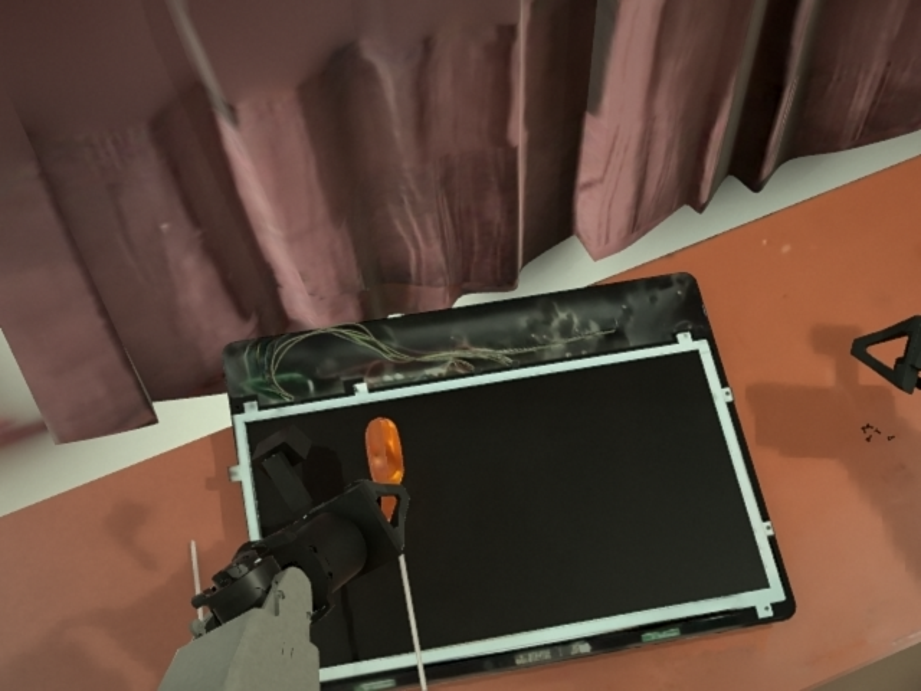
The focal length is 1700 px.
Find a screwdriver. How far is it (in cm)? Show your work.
Location: (380, 464)
Edges: (367, 453), (401, 449)
Span in pixels = sqrt((401 - 367)**2 + (453 - 449)**2) = 34 px
Real span ~ 3.0 cm
Depth = focal length * real span / span in pixels = 1700 * 3.0 / 34 = 150.0 cm
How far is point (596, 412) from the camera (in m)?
1.615
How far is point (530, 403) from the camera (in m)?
1.617
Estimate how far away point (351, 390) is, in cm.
162.8
